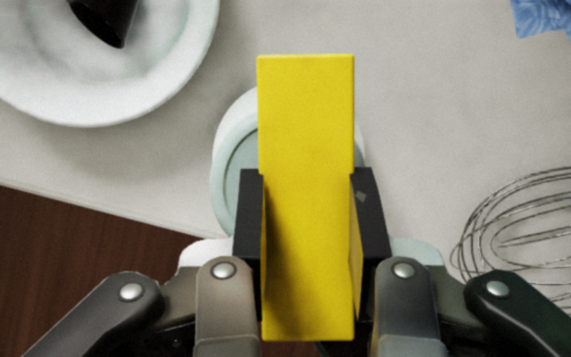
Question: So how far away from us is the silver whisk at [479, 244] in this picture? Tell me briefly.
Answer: Close to 305 mm.

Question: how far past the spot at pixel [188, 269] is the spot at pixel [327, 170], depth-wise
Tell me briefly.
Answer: Around 27 mm deeper.

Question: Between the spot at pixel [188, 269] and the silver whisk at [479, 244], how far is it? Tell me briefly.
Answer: Looks like 223 mm.

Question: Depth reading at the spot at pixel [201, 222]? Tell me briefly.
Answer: About 328 mm from the camera.

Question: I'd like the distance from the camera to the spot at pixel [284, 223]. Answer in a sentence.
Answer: Its depth is about 154 mm.

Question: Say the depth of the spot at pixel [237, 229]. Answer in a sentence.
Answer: The camera is 133 mm from the spot at pixel [237, 229].

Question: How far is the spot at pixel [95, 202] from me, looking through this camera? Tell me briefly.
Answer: 327 mm or so.

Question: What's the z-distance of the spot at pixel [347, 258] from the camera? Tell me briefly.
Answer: Estimated at 155 mm.

